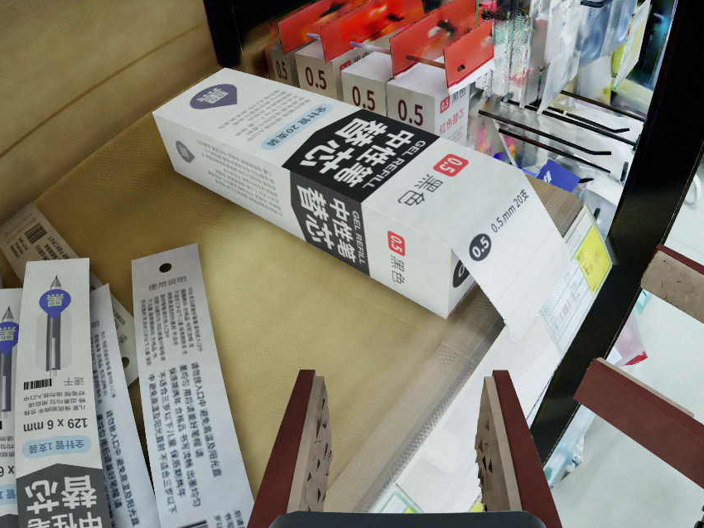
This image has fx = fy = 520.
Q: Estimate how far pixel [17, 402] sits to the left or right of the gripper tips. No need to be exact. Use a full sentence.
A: The left/right displacement of pixel [17, 402] relative to the tool tip is 15 cm left.
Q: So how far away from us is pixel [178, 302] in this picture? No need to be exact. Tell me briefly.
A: From the lens, pixel [178, 302] is about 22 cm away.
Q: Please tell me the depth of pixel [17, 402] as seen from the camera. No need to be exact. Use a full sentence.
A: From the look of it, pixel [17, 402] is 17 cm from the camera.
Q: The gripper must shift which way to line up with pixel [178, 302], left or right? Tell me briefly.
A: To center on pixel [178, 302], the arm must translate left.
